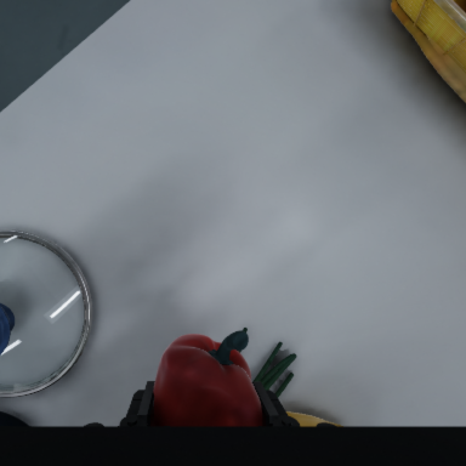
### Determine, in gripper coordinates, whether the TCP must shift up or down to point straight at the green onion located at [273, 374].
Down.

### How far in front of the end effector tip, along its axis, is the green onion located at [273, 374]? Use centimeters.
About 11.2 centimeters.

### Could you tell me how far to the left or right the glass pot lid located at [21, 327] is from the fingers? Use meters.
0.174 meters left.

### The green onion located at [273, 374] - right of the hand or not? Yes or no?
Yes.

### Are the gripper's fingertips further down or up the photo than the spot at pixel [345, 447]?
Up.

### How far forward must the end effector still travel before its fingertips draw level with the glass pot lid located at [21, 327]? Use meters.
About 0.100 meters.

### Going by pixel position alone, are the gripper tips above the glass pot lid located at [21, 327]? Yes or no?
No.

